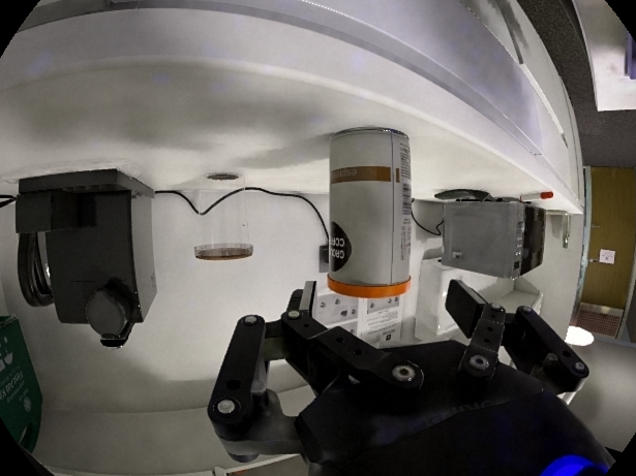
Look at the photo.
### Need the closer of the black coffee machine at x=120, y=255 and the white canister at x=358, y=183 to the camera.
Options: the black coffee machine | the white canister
the white canister

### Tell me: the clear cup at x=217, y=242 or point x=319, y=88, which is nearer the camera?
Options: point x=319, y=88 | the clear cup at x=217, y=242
point x=319, y=88

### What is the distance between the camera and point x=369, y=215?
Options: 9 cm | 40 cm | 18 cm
18 cm

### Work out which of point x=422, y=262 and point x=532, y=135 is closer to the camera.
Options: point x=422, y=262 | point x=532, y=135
point x=532, y=135

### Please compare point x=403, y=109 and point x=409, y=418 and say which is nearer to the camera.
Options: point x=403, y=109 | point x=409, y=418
point x=409, y=418

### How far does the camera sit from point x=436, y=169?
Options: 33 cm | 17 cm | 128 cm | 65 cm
33 cm

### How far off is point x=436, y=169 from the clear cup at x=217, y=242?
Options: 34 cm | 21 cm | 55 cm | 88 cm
34 cm

